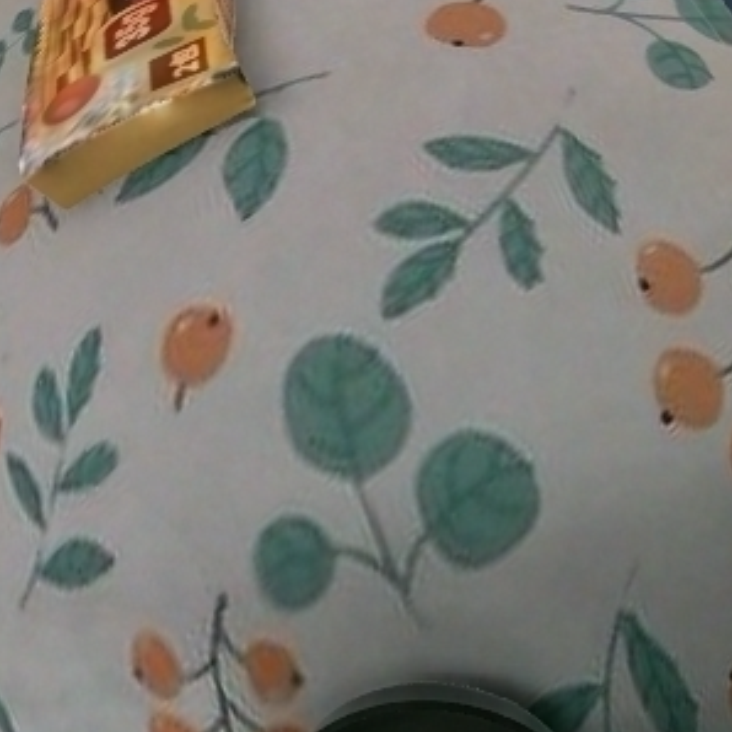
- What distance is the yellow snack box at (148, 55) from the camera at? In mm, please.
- 146 mm
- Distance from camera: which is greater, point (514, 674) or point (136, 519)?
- point (136, 519)
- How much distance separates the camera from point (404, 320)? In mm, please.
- 136 mm
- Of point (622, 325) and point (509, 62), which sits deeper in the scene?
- point (509, 62)
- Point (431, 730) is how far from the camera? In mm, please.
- 110 mm
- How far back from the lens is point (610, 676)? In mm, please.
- 108 mm
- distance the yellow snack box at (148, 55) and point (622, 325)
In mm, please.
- 159 mm
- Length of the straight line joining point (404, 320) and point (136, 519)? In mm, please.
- 89 mm
